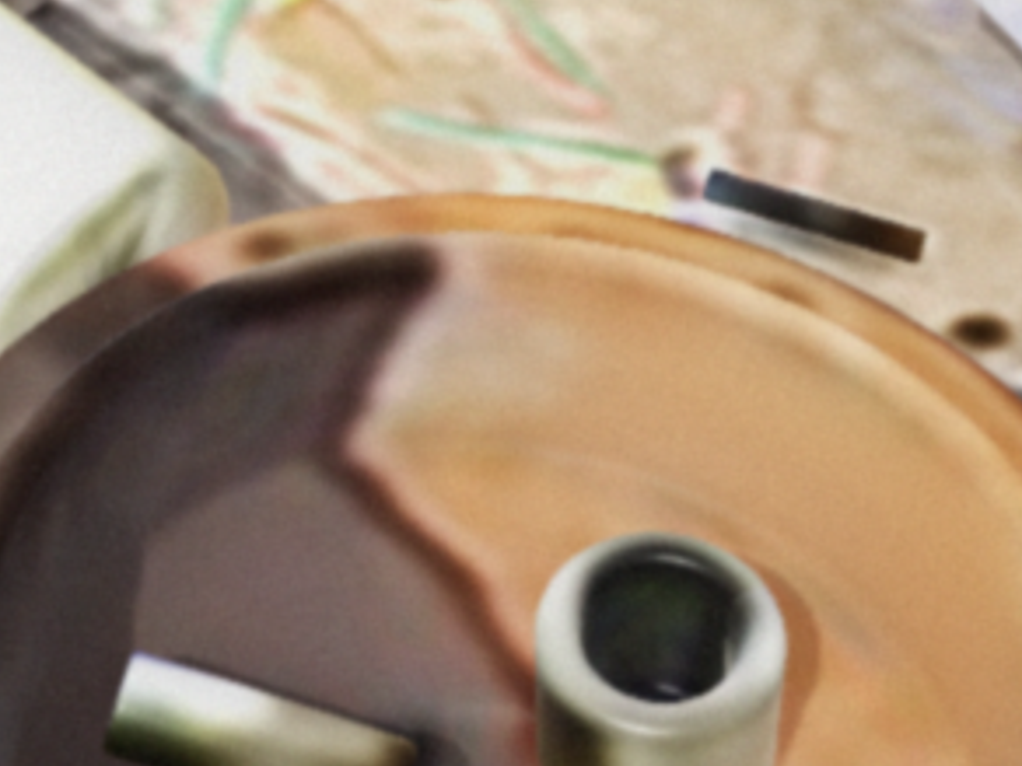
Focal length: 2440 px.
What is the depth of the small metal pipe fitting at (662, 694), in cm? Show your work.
Actual span ≈ 2.9 cm
Opposite edges: (535, 694), (779, 694)
Span in pixels = 779 − 535 = 244 px
Depth = focal length × actual span ÷ span in pixels = 2440 × 2.9 ÷ 244 = 29.0 cm
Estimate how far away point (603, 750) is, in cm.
28.5
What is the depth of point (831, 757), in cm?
30.8
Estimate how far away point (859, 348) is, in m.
0.312
